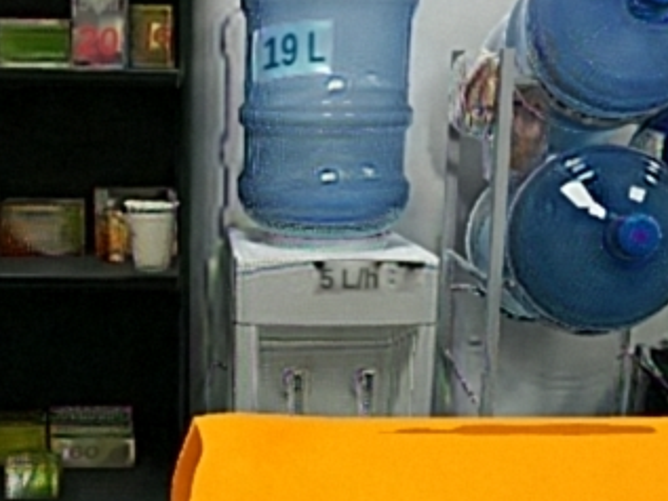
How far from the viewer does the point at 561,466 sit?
0.26 meters

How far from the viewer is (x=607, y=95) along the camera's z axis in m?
1.55

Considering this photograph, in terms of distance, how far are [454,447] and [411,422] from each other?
13 millimetres

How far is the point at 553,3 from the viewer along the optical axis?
1.54m

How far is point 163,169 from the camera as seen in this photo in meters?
1.92

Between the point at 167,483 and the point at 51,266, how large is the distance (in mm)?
418

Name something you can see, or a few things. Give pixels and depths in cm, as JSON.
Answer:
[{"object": "water jug", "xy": [593, 217], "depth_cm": 157.8}, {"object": "small box", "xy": [106, 15], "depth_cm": 163.9}]

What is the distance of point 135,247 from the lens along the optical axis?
5.174 feet

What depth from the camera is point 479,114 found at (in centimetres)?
162.9

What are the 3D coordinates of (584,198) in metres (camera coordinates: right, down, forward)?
(0.359, -0.072, 1.589)

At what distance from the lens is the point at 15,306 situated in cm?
192.0

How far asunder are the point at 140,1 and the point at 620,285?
939 millimetres

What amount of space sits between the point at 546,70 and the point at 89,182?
0.82 metres

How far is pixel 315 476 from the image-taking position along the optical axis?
0.825 ft

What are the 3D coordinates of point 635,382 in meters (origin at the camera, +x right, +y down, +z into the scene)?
(0.530, 0.236, 1.935)
